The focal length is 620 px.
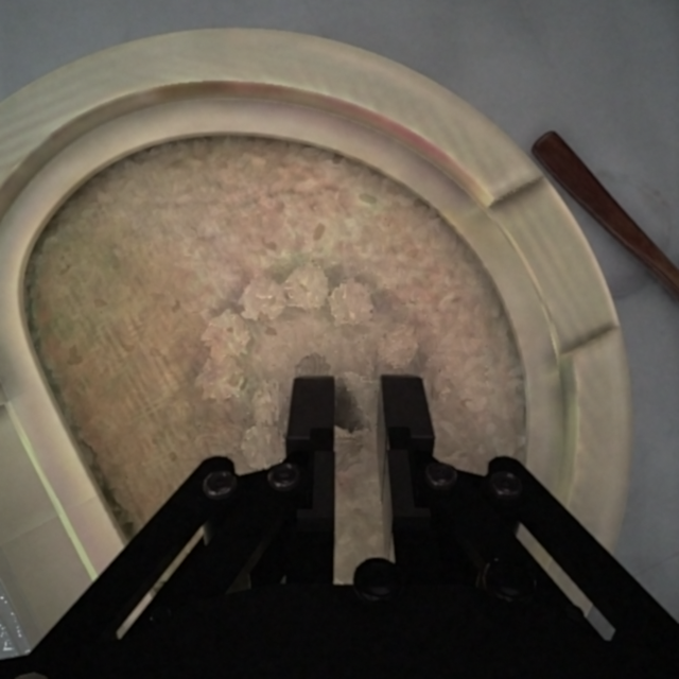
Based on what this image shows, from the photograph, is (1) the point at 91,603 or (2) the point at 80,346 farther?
(2) the point at 80,346

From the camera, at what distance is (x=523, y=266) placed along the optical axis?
15.7 cm

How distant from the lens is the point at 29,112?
149mm

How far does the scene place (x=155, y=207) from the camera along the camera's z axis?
16.2cm

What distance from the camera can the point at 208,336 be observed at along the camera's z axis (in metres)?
0.160

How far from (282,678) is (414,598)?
18 millimetres

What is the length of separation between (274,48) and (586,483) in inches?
5.09

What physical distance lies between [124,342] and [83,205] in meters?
0.037

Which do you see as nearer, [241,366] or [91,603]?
[91,603]

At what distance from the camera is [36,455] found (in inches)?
6.06

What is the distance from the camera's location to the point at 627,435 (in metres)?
0.151

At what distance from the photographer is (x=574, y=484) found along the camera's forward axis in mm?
149

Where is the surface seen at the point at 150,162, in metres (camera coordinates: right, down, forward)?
(-0.050, -0.046, 0.162)

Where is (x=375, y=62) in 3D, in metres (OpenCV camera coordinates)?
(0.009, -0.068, 0.152)

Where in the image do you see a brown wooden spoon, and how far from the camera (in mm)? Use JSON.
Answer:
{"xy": [571, 179], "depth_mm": 299}

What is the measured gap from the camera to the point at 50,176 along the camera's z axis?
0.156m

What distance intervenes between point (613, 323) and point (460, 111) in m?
0.065

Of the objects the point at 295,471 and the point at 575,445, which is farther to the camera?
the point at 575,445
